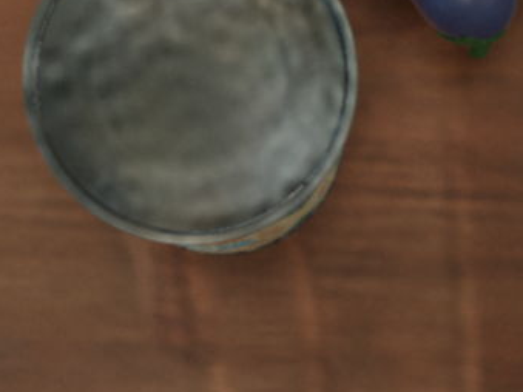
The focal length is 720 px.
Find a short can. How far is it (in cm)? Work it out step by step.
Location: (141, 113)
Endpoints: (27, 33), (352, 120)
Span in pixels = sqrt((352 - 27)^2 + (120 - 33)^2) = 336 px
Physical span ≈ 6.6 cm
Depth = focal length * physical span / span in pixels = 720 * 6.6 / 336 = 14.1 cm
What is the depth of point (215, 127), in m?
0.142
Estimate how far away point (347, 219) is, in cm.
19.4
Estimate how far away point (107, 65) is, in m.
0.142
